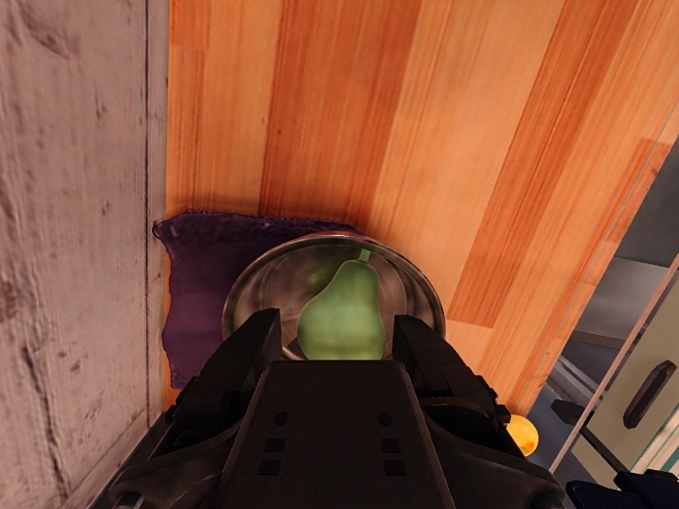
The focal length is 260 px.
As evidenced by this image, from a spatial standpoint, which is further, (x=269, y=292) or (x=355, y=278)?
(x=269, y=292)

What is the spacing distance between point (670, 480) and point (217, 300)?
0.358m

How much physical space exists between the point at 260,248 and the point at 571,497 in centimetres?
26.3

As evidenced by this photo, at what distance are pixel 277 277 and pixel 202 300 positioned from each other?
0.149 feet

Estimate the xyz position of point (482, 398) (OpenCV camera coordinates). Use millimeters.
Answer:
(39, 39, 69)

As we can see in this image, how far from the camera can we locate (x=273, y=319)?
0.108m

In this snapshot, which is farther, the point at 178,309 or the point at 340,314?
the point at 178,309

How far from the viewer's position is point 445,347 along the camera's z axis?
0.295 feet

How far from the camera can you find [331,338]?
3.97 inches

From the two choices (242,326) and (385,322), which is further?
(385,322)

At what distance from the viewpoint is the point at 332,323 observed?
0.103 metres

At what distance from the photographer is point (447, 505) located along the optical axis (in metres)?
0.028

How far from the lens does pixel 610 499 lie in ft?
0.580

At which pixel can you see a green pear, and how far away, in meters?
(355,323), 0.103 meters

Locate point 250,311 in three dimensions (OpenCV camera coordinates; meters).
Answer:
(-0.047, 0.030, 0.134)

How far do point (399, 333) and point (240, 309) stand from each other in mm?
71

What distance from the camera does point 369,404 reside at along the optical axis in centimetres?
4.0

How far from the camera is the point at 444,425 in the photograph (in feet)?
0.210
